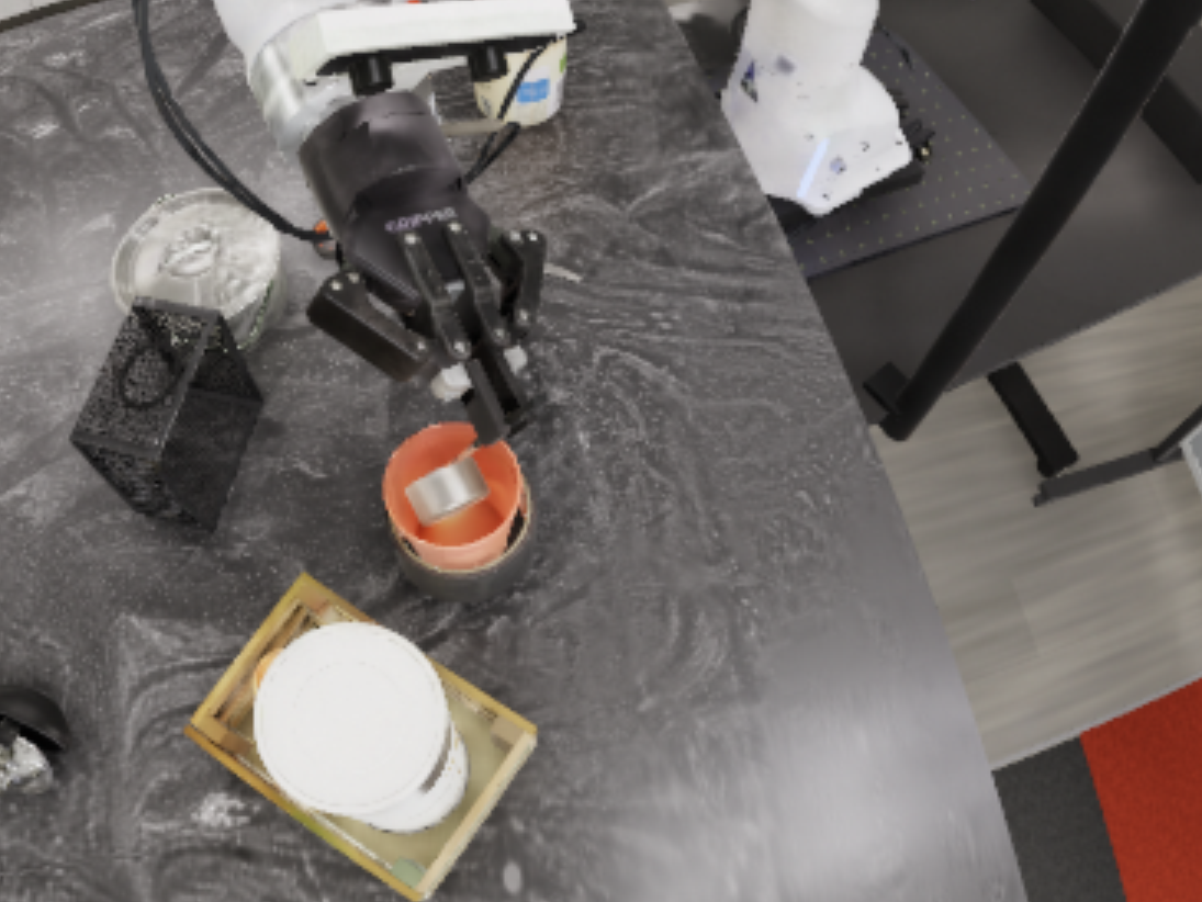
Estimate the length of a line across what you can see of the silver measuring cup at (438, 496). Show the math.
True size ~ 4.3 cm
Edges: (415, 513), (480, 468)
Size in pixels = sqrt((480 - 415)**2 + (513 - 468)**2) = 79 px
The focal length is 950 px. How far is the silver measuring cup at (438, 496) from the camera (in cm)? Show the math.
Distance from the camera = focal length * true size / size in pixels = 950 * 4.3 / 79 = 51.7 cm
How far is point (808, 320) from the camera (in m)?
0.65
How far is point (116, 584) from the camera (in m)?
0.57
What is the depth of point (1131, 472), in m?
1.58
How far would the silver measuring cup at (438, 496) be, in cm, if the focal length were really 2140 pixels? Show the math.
Distance from the camera = focal length * true size / size in pixels = 2140 * 4.3 / 79 = 116.5 cm
